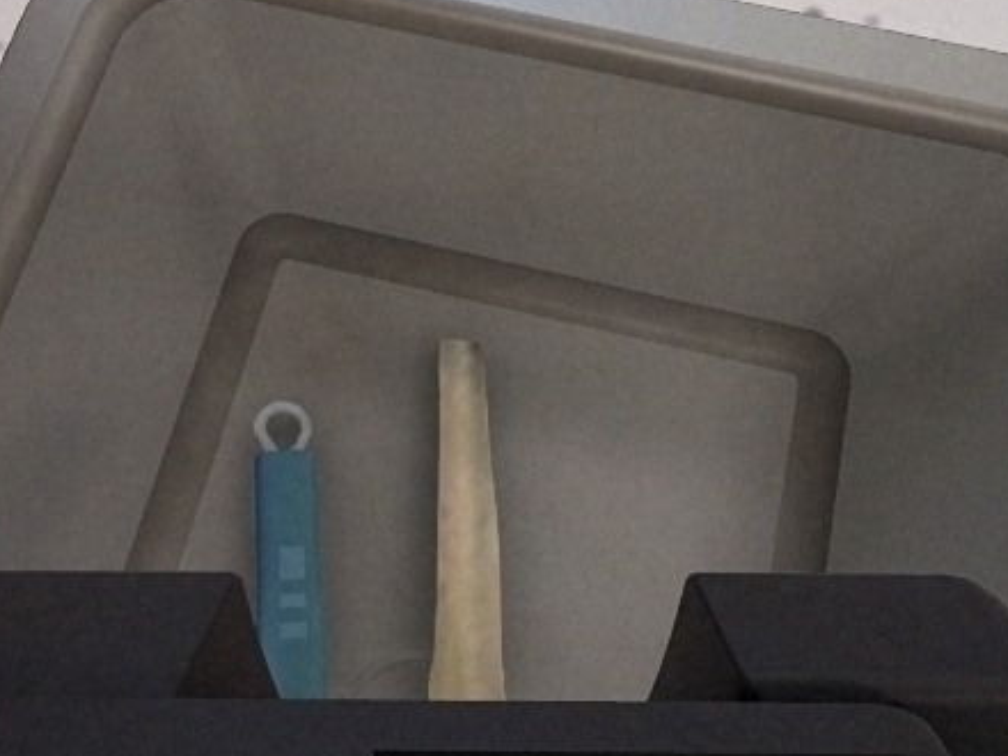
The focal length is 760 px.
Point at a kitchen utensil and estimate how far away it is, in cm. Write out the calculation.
Position in the image: (294, 667)
Endpoints: (254, 551), (318, 549)
Span in pixels = √((318 - 254)² + (551 - 549)²) = 64 px
Real span ≈ 1.3 cm
Depth = focal length · real span / span in pixels = 760 · 1.3 / 64 = 15.4 cm
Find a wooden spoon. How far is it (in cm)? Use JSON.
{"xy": [457, 589], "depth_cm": 15.3}
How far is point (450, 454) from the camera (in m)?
0.164
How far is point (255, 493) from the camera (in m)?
0.163
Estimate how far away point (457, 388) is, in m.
0.169
